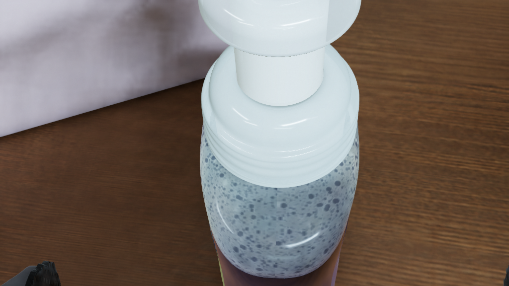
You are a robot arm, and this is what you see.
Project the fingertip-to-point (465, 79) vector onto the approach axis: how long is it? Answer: 217 millimetres
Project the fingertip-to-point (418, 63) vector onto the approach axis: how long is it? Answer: 228 millimetres
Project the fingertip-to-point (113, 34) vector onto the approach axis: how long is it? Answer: 186 millimetres
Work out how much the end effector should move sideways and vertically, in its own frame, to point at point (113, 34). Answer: left by 69 millimetres / down by 20 millimetres
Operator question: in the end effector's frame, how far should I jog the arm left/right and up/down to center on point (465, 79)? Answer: right by 104 millimetres / down by 55 millimetres
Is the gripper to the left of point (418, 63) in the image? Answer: yes
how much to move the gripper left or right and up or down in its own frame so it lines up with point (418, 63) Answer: right by 82 millimetres / down by 51 millimetres
